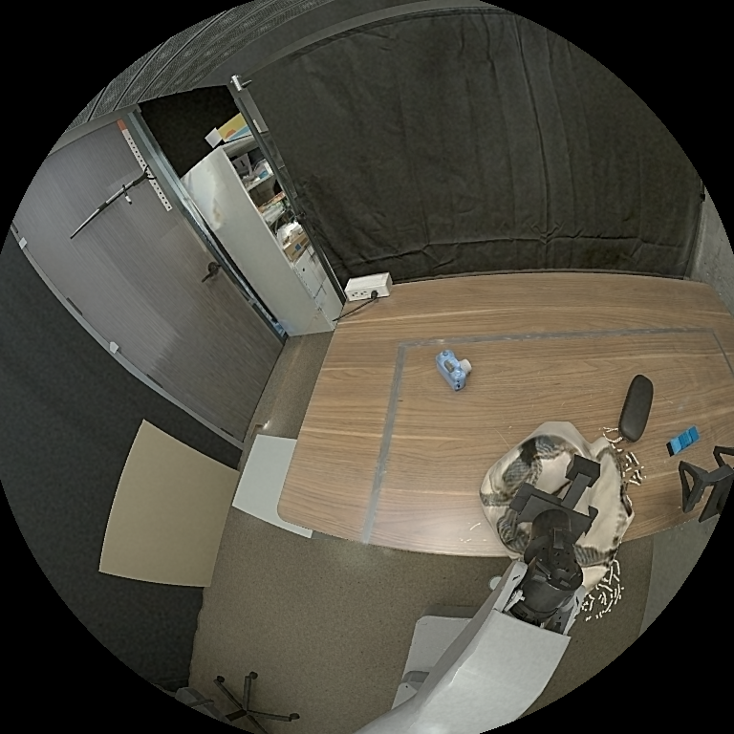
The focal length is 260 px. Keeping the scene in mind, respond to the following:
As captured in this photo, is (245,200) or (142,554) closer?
(142,554)

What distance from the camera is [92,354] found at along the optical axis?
0.776m

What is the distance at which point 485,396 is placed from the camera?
19.77 inches

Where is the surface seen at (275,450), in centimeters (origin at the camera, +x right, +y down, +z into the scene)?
(-47.6, 43.6, 127.6)

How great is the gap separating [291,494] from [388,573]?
2.994ft

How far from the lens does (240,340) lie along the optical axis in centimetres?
182.5

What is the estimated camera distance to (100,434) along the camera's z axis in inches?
31.02

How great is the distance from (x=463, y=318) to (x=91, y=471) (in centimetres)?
170.6

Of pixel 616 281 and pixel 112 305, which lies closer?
pixel 616 281

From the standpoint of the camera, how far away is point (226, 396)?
1.681 meters

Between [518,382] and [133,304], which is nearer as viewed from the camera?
[518,382]

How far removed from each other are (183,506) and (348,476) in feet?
4.538

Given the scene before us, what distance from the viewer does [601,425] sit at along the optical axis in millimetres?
364

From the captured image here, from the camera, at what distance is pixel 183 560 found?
103.3 cm

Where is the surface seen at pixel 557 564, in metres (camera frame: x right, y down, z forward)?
(0.173, 0.180, 0.147)

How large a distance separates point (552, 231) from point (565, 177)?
0.191 meters

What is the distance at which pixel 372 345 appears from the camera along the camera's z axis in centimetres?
69.3
